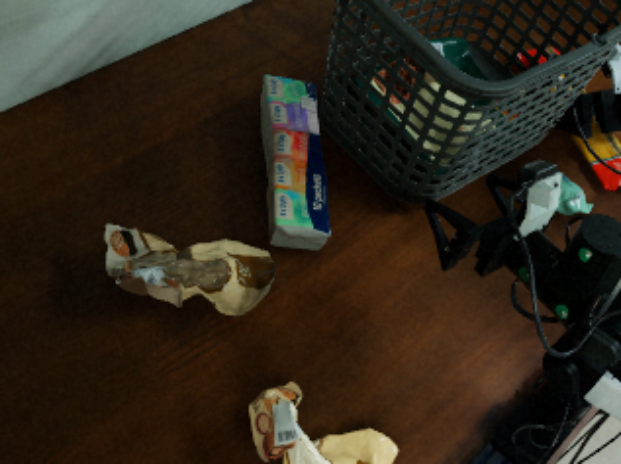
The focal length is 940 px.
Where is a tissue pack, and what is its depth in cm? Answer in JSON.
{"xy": [286, 167], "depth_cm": 121.6}
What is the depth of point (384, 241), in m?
1.283
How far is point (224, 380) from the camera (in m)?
1.084
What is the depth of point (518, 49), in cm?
148.0
